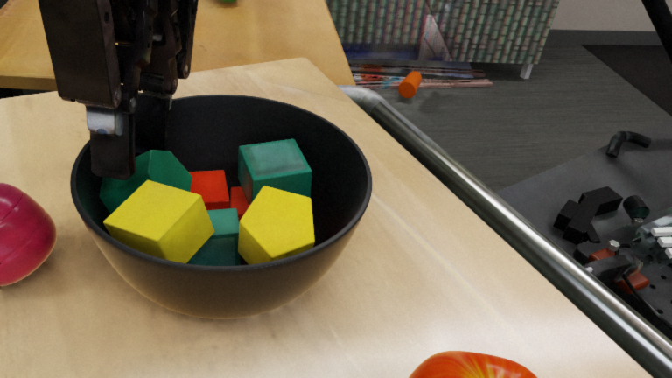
From the viewpoint of this photo, the point at 69,269 is 35.0 cm away.
Of the point at 250,143 and the point at 304,81, the one in front from the camera's view is the point at 250,143.
From the viewpoint of this photo, the point at 325,87 is 56.9 cm away.
The camera sees the point at 217,124 at a depth of 41.2 cm.
The camera sees the point at 402,180 at a depth of 46.1 cm.
